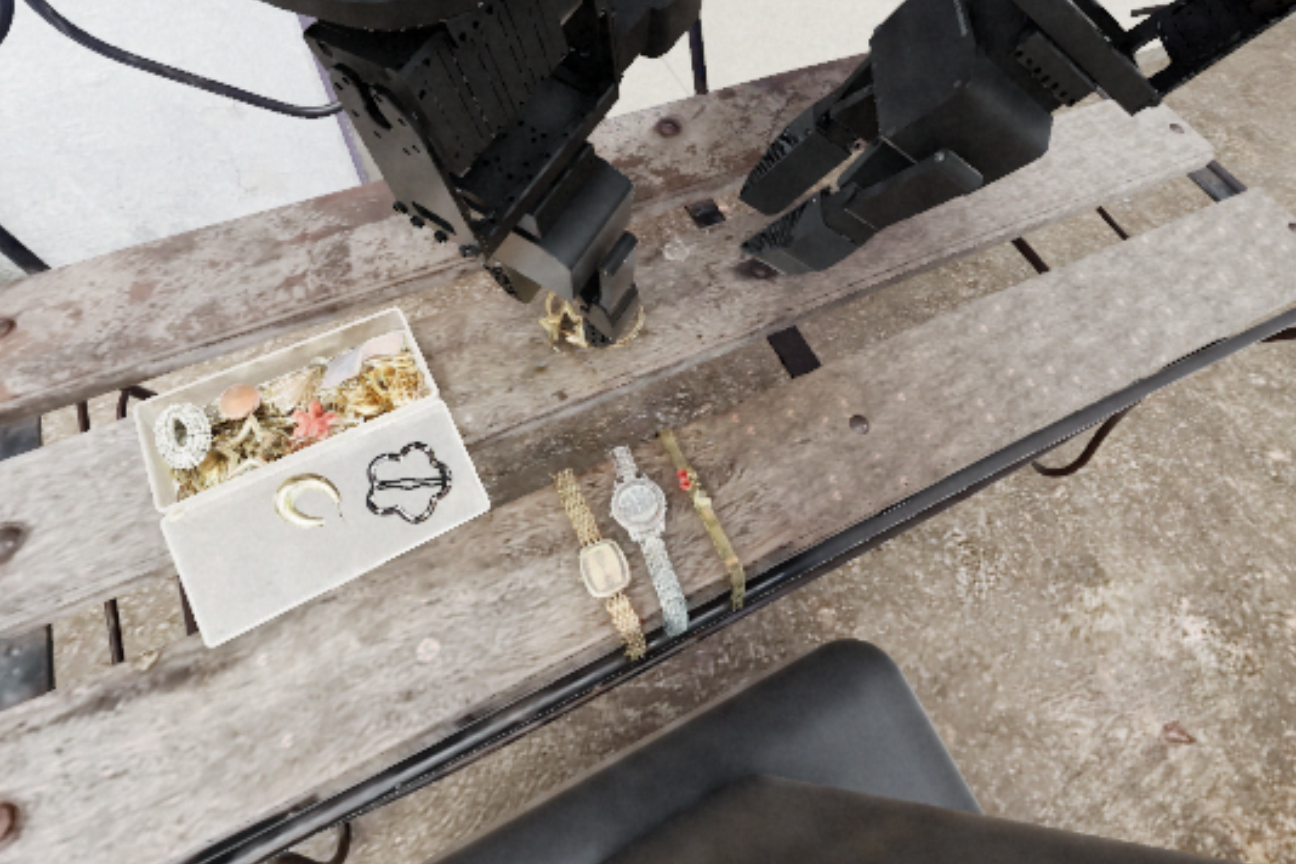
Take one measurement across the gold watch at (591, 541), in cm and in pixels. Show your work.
True size: about 11.5 cm
Edge pixels: (563, 471), (638, 659)
Size in pixels = sqrt((638 - 563)^2 + (659 - 471)^2) = 202 px
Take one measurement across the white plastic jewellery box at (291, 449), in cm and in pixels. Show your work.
True size: about 14.5 cm
Edge pixels: (251, 361), (350, 579)
Size in pixels = sqrt((350 - 251)^2 + (579 - 361)^2) = 239 px
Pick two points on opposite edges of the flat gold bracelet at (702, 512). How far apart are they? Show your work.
True size: about 11.5 cm
Edge pixels: (666, 427), (742, 603)
Size in pixels = sqrt((742 - 666)^2 + (603 - 427)^2) = 192 px
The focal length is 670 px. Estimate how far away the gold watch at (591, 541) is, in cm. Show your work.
Depth = focal length * true size / size in pixels = 670 * 11.5 / 202 = 38.1 cm
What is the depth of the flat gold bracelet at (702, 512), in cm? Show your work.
Depth = focal length * true size / size in pixels = 670 * 11.5 / 192 = 40.1 cm
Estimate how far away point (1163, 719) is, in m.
0.793
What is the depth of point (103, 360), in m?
0.420
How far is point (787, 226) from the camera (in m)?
0.342
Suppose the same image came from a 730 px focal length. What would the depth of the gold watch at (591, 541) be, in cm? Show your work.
Depth = focal length * true size / size in pixels = 730 * 11.5 / 202 = 41.6 cm
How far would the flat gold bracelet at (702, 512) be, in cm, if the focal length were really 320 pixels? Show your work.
Depth = focal length * true size / size in pixels = 320 * 11.5 / 192 = 19.2 cm
